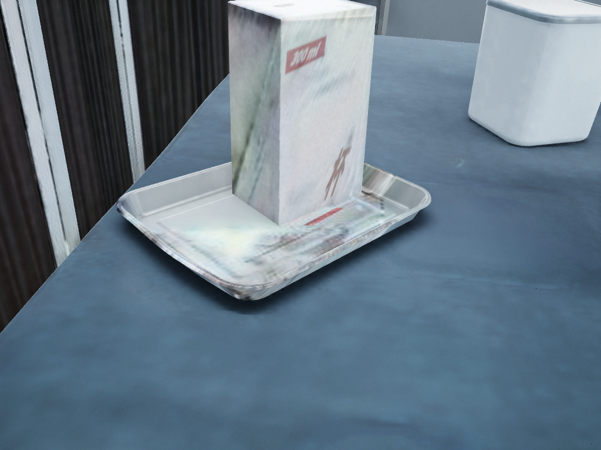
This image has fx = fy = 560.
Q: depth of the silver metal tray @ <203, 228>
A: Roughly 51.4 cm
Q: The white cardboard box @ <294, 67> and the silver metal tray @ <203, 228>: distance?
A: Roughly 16.8 cm
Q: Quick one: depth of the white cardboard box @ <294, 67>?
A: Roughly 46.1 cm
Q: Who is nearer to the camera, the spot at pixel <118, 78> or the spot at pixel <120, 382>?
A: The spot at pixel <120, 382>
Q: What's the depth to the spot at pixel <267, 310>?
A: Roughly 42.3 cm
